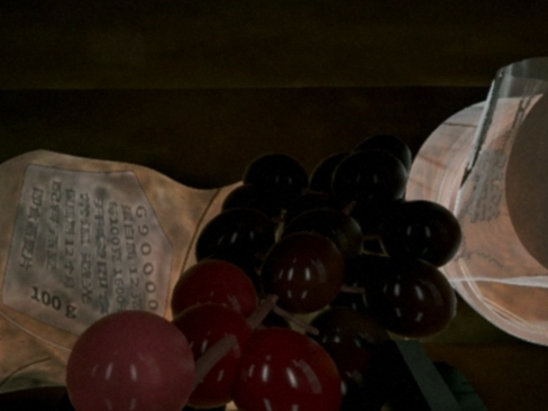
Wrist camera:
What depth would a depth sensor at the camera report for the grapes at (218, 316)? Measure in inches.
4.9 inches, roughly.
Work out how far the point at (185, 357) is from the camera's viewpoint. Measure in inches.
That's 4.1 inches.
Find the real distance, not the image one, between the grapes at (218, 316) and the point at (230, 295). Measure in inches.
About 0.7 inches apart.
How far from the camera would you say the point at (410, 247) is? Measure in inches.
I'd say 6.9 inches.
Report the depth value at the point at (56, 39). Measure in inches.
About 3.3 inches.
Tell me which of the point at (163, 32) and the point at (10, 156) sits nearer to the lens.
The point at (163, 32) is in front.
